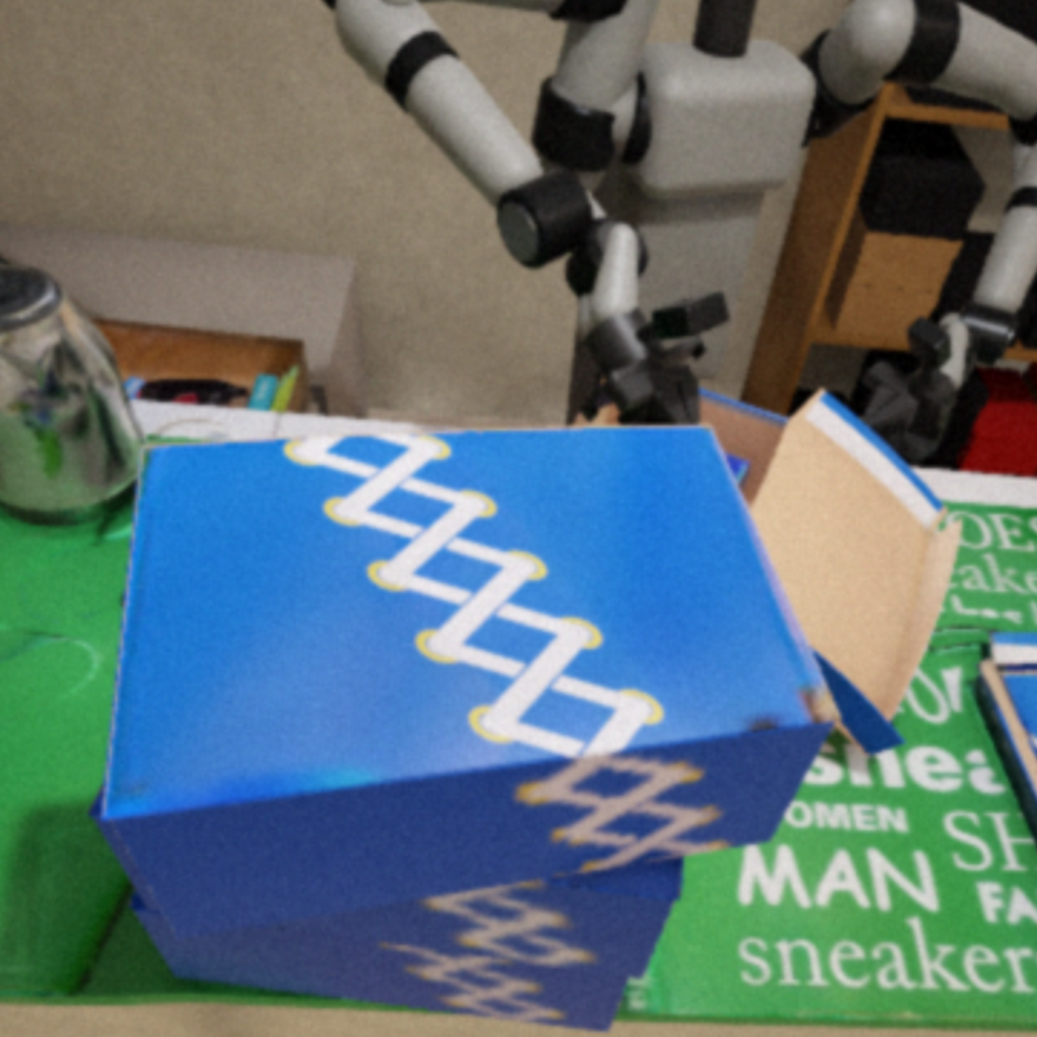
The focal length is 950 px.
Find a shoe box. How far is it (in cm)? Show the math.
Pixel: (334, 665)
Endpoints: (112, 700), (784, 591)
Span in pixels = sqrt((784 - 112)^2 + (700 - 591)^2) = 681 px
Actual span: about 31.8 cm
Distance from the camera = focal length * actual span / span in pixels = 950 * 31.8 / 681 = 44.4 cm
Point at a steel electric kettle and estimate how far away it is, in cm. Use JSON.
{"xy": [21, 374], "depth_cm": 82.6}
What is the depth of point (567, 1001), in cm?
64.9
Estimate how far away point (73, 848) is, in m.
0.734
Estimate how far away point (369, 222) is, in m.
2.248
